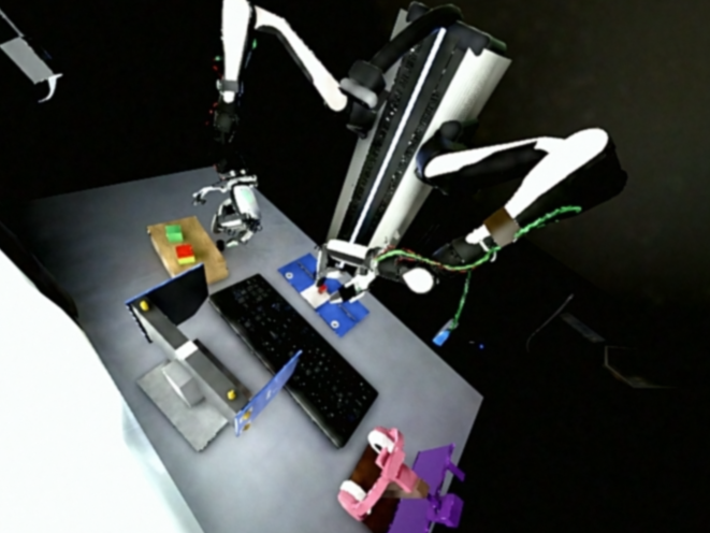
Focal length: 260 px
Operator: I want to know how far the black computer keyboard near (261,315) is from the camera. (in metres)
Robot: ~0.633 m
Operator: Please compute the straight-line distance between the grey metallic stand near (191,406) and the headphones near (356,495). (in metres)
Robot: ~0.336 m
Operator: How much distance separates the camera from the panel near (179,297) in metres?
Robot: ~0.497 m
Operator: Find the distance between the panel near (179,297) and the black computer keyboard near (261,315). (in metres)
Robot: ~0.185 m
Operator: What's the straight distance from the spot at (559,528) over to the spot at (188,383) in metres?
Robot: ~0.938 m
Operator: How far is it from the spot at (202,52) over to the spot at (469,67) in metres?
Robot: ~0.946 m
